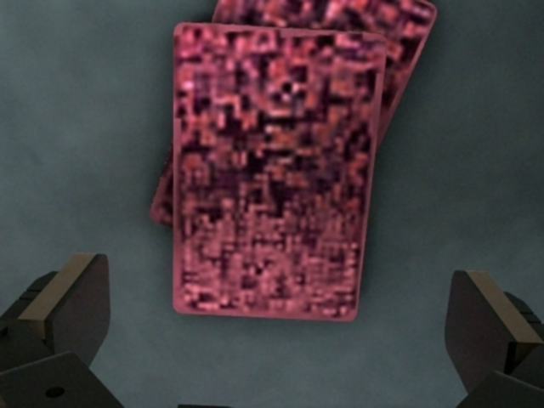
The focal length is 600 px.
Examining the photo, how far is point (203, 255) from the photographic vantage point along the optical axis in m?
0.187

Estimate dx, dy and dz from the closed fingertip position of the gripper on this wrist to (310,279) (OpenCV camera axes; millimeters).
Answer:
(10, 2, 33)

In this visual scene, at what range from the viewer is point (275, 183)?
0.179 m

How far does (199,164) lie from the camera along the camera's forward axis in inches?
6.99

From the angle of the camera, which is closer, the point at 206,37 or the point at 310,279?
the point at 206,37

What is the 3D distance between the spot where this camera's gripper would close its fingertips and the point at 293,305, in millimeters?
38

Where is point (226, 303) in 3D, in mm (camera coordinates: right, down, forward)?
(-15, 32, 192)

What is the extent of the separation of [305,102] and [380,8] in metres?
0.034

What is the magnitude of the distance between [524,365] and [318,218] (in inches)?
3.49

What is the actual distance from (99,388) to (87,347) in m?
0.055

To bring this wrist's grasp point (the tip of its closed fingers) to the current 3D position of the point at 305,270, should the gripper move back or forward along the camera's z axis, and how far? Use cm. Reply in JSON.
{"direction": "forward", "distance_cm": 3.2}

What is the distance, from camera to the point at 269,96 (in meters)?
0.171

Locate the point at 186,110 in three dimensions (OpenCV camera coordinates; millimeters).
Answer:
(-25, -27, 172)

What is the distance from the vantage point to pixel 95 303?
0.140 metres

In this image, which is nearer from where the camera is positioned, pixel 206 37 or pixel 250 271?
pixel 206 37

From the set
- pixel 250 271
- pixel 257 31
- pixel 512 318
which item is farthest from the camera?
pixel 250 271

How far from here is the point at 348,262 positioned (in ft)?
0.616

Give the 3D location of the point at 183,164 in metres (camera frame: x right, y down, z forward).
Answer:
(-0.026, -0.012, 0.177)

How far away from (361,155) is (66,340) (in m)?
0.097

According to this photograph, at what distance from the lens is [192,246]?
7.32 inches

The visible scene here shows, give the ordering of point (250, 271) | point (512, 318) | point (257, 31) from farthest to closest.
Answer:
point (250, 271) → point (257, 31) → point (512, 318)

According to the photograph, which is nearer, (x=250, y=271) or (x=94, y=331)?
(x=94, y=331)

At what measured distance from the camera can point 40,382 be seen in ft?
0.273

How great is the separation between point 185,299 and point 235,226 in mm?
30

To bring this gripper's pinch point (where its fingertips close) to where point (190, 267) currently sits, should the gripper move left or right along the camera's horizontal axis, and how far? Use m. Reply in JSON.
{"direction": "left", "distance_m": 0.027}

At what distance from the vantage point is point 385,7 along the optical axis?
0.169 m

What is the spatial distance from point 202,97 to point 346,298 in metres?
0.078
